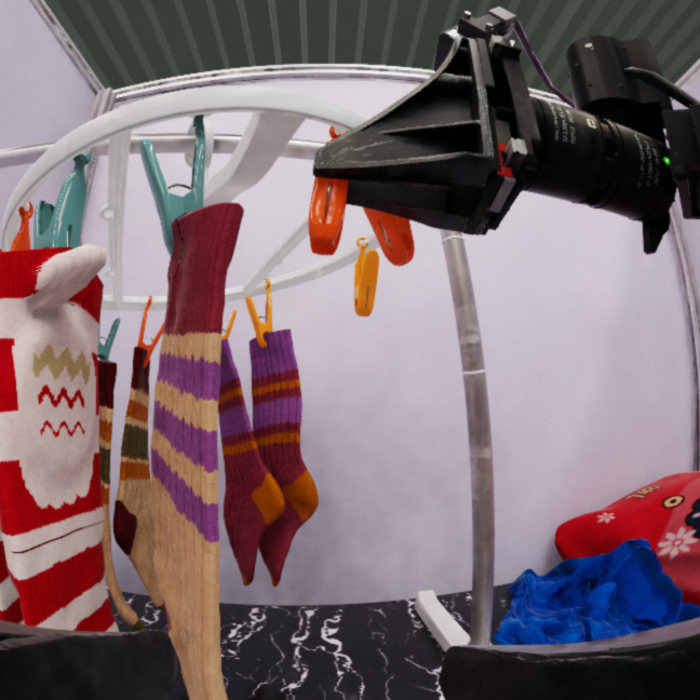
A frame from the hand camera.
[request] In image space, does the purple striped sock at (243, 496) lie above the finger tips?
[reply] yes
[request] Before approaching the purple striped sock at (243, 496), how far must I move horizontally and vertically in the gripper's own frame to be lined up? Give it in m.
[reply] 0.082 m to the left, then 0.127 m down
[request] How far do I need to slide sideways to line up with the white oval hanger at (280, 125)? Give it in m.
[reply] 0.017 m to the left
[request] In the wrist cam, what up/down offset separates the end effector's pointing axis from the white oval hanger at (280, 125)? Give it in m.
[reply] 0.164 m up
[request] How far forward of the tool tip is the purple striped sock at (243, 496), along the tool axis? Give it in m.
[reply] roughly 0.341 m
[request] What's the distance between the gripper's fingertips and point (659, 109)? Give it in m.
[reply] roughly 0.306 m
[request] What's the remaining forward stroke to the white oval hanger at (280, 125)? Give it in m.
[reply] roughly 0.124 m
